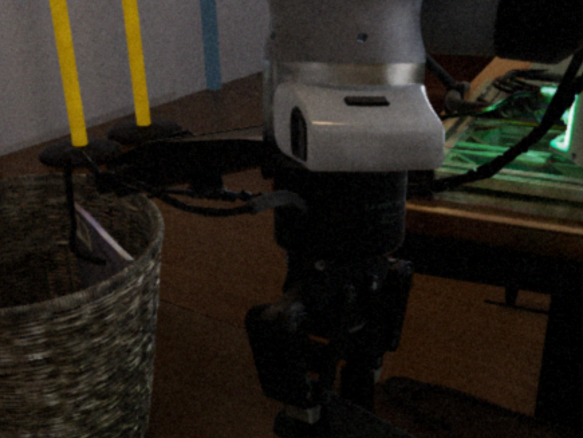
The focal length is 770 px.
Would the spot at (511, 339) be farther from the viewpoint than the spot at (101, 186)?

Yep

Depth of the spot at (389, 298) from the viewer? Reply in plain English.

The camera's distance to the spot at (389, 298) comes out to 499 millimetres.

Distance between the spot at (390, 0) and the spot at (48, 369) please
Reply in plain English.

Measured in 3D, the distance from the spot at (390, 0) to the spot at (48, 369) is 508 millimetres.

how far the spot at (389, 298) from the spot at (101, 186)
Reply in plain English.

From the spot at (389, 298) to the spot at (101, 186) it is 201 millimetres.

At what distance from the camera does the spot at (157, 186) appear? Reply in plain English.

The distance from the camera to the spot at (157, 186) is 414 millimetres.

